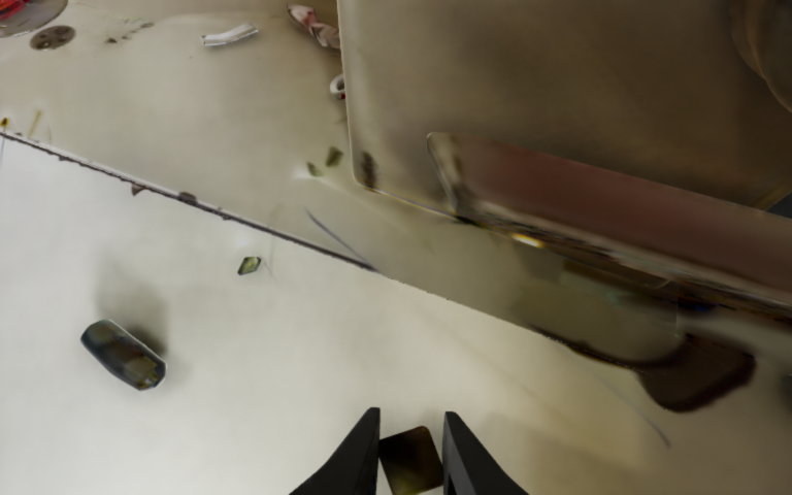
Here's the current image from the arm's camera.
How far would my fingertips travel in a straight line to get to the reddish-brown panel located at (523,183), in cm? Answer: 7.2 centimeters away.
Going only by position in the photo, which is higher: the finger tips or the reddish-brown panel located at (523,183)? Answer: The reddish-brown panel located at (523,183) is higher in the photo.
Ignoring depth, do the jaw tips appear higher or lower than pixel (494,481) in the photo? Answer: The jaw tips are higher in the photo.
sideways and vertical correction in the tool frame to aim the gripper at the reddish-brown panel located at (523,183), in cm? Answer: The alignment correction needed for the reddish-brown panel located at (523,183) in the tool frame is 2.7 centimeters to the right and 6.6 centimeters up.
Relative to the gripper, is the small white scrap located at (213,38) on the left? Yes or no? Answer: yes
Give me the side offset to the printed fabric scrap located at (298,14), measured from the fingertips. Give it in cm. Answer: 7.0 centimeters to the left, approximately.
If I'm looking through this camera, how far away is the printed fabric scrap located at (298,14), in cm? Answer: I'd estimate 23.2 centimeters.
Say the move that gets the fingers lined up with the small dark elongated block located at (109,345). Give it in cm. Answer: 10.0 centimeters to the left and 1.0 centimeters up to line up with the small dark elongated block located at (109,345).
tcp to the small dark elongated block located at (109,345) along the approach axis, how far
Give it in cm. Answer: Close to 2.1 centimeters.
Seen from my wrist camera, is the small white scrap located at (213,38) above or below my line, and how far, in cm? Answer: Go 13.0 centimeters up.
